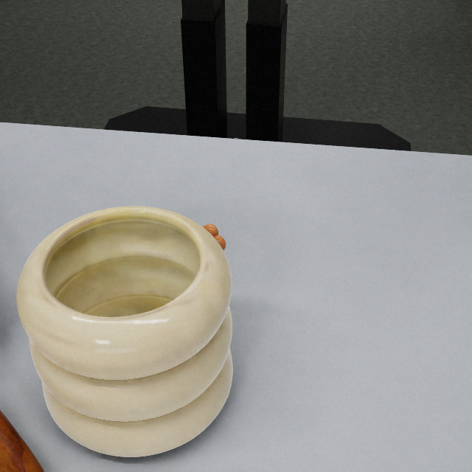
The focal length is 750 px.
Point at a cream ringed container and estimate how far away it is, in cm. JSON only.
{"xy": [104, 368], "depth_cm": 32.9}
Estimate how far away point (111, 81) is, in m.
2.164
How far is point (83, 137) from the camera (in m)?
0.622
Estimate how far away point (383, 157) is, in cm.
59.6
